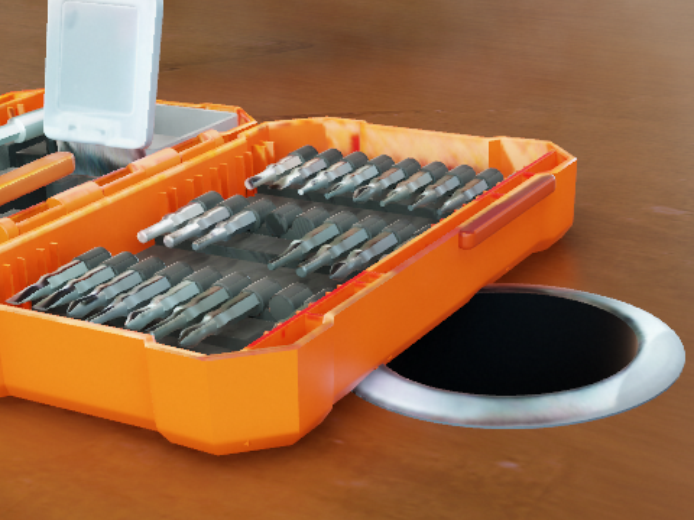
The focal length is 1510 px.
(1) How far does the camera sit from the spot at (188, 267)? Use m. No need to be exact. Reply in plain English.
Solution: Depth: 0.32 m.
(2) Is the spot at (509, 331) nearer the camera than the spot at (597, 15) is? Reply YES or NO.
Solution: YES.
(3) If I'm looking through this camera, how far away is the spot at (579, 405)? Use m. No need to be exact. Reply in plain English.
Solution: Close to 0.27 m.
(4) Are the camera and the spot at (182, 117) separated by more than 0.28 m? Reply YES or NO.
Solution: YES.
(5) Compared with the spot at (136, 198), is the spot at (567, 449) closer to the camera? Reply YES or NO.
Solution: YES.
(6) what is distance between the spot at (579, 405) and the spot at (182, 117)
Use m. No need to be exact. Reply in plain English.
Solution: About 0.18 m, straight-line.
